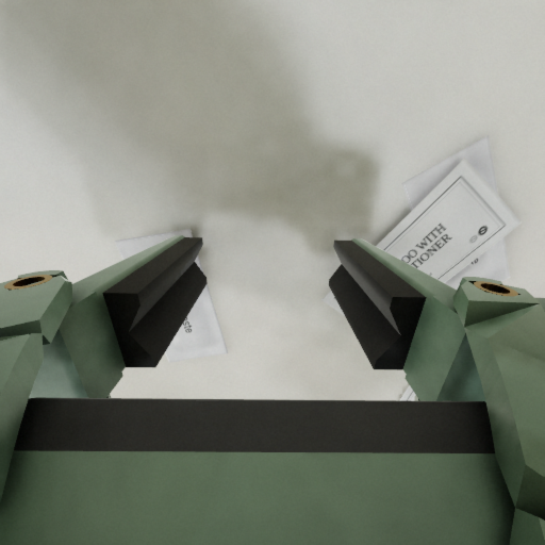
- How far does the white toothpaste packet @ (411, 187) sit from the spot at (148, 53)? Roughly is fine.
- 5 inches
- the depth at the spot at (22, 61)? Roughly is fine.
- 3 inches
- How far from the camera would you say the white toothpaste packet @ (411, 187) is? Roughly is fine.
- 4 inches
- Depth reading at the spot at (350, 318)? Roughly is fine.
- 3 inches
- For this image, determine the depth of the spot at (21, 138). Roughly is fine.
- 4 inches
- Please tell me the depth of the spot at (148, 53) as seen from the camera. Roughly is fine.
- 3 inches
